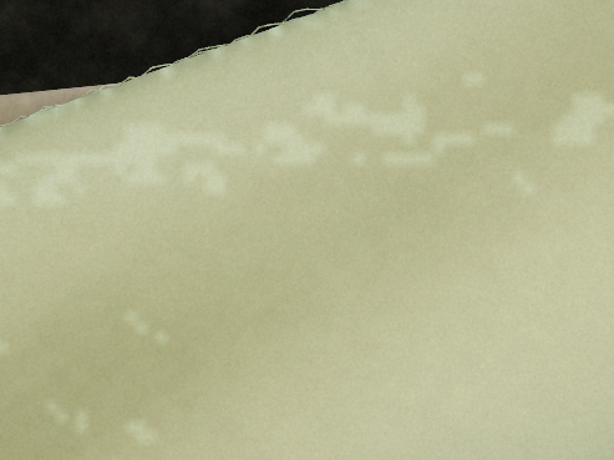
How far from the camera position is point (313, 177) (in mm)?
597

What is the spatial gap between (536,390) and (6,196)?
6.6cm

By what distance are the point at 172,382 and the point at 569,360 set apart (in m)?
0.047

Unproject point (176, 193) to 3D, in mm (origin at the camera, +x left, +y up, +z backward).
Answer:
(15, 4, -597)

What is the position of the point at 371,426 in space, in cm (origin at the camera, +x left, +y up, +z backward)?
(-0.8, -2.3, -59.1)

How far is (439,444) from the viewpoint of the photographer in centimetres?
59.1

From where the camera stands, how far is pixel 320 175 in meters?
0.597

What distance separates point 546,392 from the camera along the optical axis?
0.592m

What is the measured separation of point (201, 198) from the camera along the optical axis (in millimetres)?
597

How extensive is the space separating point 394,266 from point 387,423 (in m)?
0.019

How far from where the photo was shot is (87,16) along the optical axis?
1.356 m

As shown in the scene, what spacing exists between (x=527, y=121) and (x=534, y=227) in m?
0.013

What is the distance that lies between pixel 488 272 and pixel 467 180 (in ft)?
0.037

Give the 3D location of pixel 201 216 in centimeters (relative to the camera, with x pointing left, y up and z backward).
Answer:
(1.2, 0.2, -59.6)

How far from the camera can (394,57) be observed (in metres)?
0.600

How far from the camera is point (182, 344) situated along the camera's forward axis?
59.3 centimetres

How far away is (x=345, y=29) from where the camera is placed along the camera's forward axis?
1.972 feet
